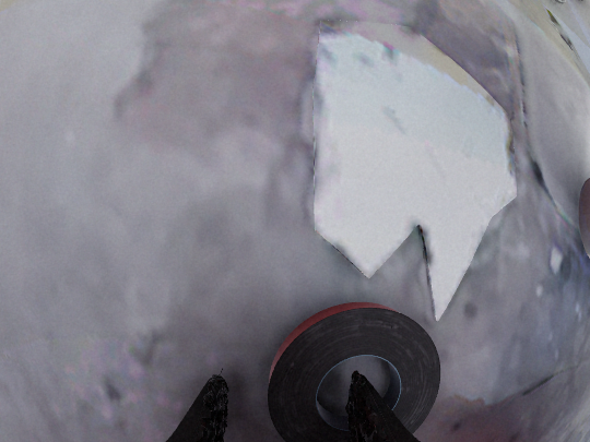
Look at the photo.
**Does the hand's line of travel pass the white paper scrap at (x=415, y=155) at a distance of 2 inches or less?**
no

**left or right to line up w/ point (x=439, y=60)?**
right

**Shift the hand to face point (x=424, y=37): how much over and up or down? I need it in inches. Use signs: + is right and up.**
[2.9, 5.1]

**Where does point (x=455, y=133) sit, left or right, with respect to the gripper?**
right

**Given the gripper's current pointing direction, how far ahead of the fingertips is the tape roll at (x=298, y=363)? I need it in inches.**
0.2

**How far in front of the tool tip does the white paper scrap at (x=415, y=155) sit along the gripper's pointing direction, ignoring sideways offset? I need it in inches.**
2.3

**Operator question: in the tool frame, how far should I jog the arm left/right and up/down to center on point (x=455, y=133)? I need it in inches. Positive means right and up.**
[3.1, 3.3]

